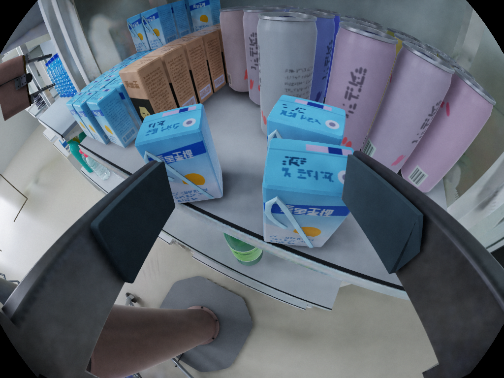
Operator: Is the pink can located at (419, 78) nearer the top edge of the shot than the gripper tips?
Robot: Yes.
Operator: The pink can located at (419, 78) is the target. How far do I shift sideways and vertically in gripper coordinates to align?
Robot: Right by 124 millimeters and up by 64 millimeters.
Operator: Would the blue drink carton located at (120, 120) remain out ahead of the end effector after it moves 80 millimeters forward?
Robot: Yes.
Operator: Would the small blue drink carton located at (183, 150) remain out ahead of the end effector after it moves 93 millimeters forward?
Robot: No.
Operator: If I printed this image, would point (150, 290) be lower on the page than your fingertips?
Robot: Yes.
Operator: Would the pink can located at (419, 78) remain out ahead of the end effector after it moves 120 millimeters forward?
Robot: No.
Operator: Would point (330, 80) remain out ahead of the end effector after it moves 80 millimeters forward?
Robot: Yes.
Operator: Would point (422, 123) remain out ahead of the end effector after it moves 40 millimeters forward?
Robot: Yes.
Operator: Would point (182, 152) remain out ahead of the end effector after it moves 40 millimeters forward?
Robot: Yes.
